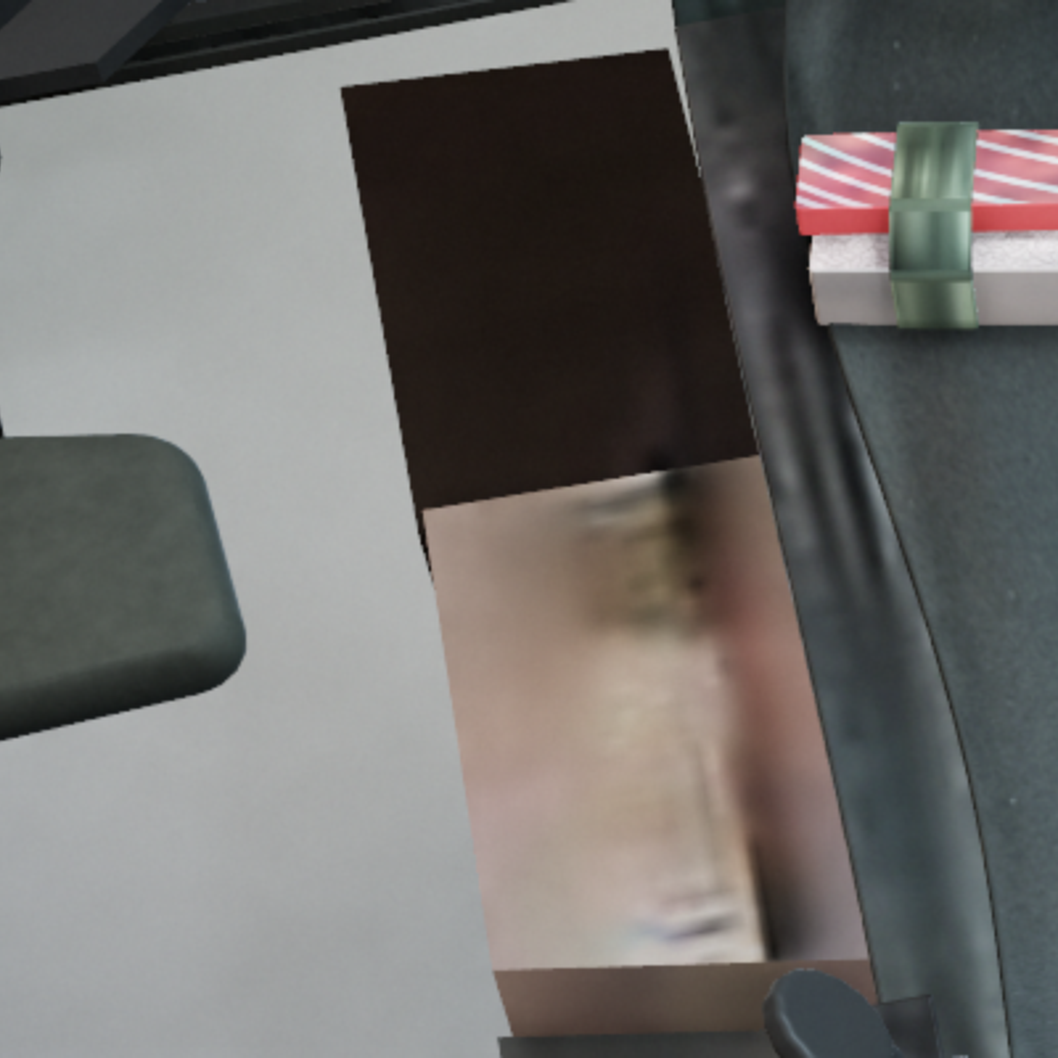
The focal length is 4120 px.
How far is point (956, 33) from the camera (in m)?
1.117
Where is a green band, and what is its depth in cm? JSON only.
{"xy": [916, 284], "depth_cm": 103.6}
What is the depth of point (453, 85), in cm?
157.9
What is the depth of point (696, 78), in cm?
111.9
